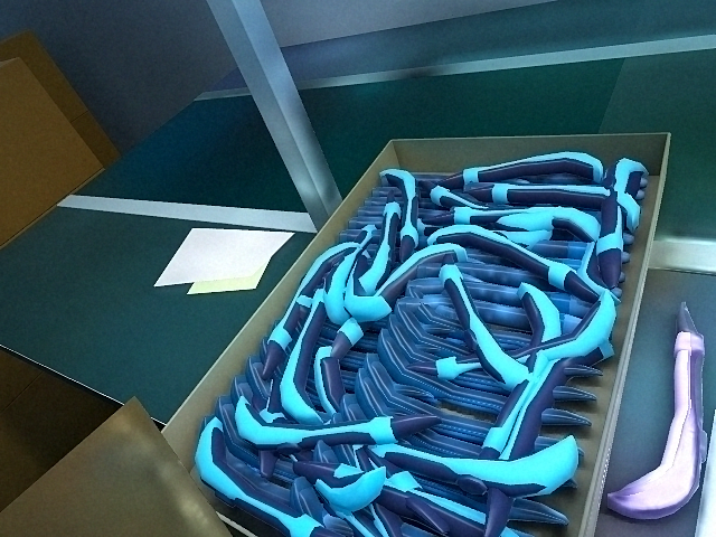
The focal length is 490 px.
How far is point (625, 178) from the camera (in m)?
0.517
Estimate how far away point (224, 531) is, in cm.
32.9
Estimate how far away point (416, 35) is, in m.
1.211
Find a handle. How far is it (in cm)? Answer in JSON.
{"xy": [566, 274], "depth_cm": 44.9}
